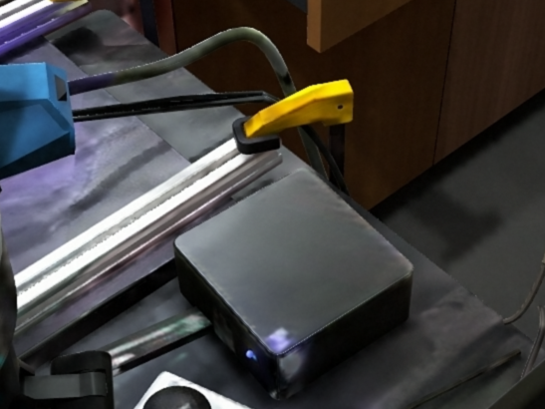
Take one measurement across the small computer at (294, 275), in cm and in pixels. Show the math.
True size ≈ 12.7 cm
Endpoints: (244, 198), (348, 358)
Size in pixels = √((348 - 244)² + (358 - 198)²) = 191 px
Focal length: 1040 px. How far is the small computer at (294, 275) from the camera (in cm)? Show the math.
Distance = focal length × true size / size in pixels = 1040 × 12.7 / 191 = 69.2 cm
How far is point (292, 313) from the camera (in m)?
0.64
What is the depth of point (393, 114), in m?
1.64
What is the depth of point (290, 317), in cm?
63.5
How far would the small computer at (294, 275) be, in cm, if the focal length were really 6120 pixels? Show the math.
Distance = focal length × true size / size in pixels = 6120 × 12.7 / 191 = 406.9 cm
